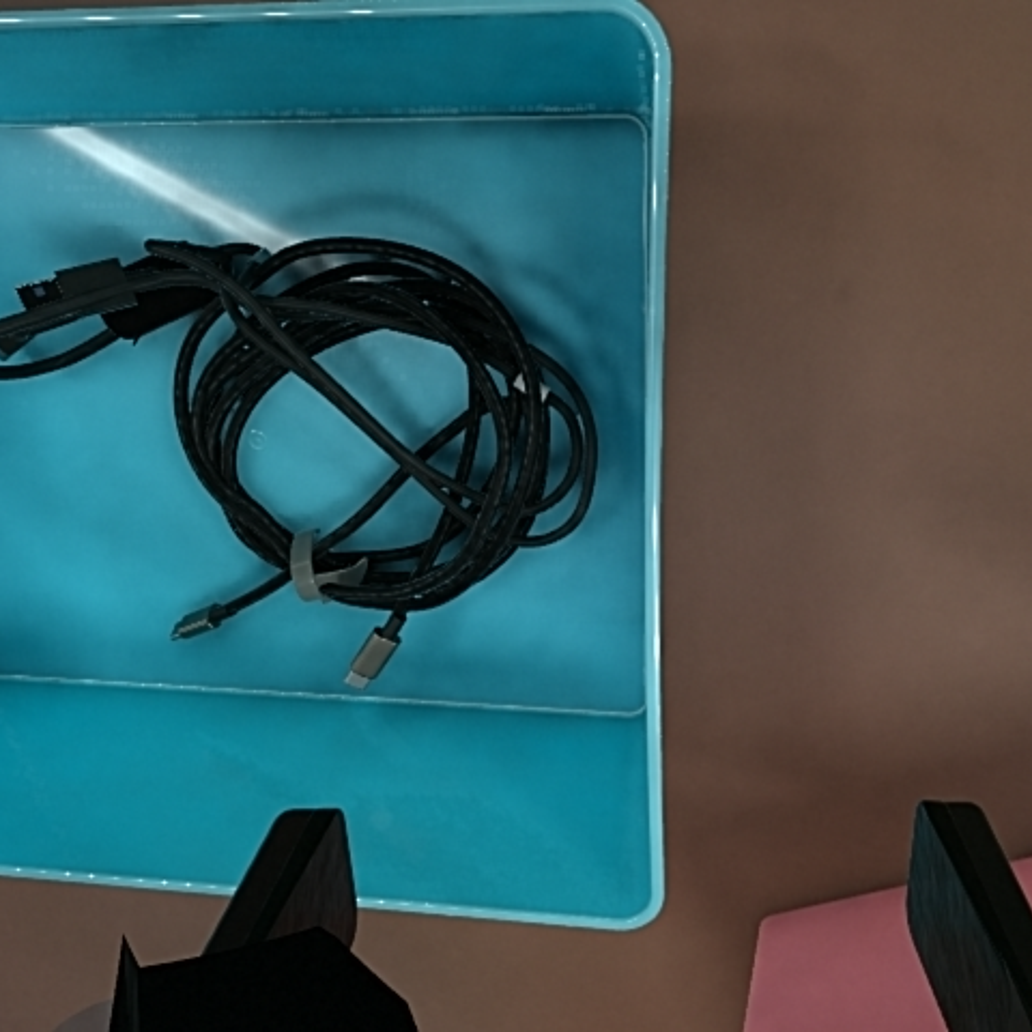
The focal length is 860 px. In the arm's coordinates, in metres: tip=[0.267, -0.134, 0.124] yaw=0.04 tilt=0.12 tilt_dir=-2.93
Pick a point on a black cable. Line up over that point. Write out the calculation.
Black cable: at (173, 291)
Going straight down, the gripper lands at: (700, 468)
Gap right in the image ≈ -0.181 m
Gap up in the image ≈ 0.062 m
Image right, in the arm's axes = (cos(yaw), sin(yaw)) = (cos(0.04), sin(0.04)) = (0.999, 0.040)
Image up, in the arm's axes = (-sin(yaw), cos(yaw)) = (-0.040, 0.999)
Move = gap right · image right + gap up · image up = -0.181 · (0.999, 0.040) + 0.062 · (-0.040, 0.999) = (-0.183, 0.055) m
New position = tip + move = (0.267, -0.134) + (-0.183, 0.055) = (0.084, -0.079) m
Distance to move = √((-0.183)² + 0.055²) = 0.191 m
Already lined up (within 0.02 m)? 0.191 ≥ 0.02, so no
